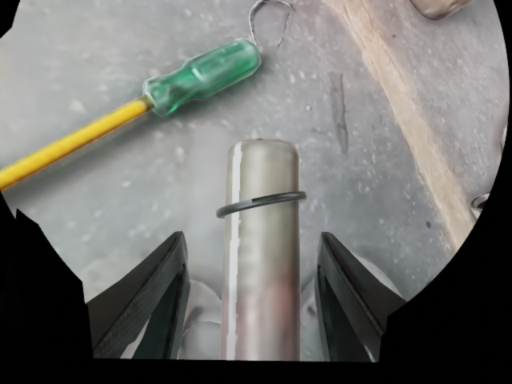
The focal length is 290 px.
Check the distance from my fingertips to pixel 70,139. 10.9 cm, roughly.
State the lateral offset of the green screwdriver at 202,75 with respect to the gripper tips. It comes to 3.1 cm to the left.
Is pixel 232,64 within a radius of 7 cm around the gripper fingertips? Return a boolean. false
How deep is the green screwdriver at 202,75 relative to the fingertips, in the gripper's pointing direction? The green screwdriver at 202,75: 10.6 cm.
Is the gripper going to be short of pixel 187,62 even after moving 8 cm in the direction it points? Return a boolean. true
